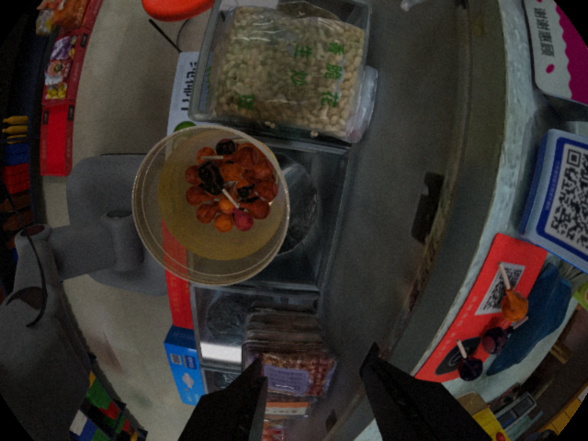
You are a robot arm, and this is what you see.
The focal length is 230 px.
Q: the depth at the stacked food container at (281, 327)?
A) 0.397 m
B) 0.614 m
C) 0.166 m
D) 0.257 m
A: A) 0.397 m
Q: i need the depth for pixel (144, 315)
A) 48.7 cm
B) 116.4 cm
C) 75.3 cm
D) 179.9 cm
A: B) 116.4 cm
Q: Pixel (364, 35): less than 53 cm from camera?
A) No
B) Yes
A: B) Yes
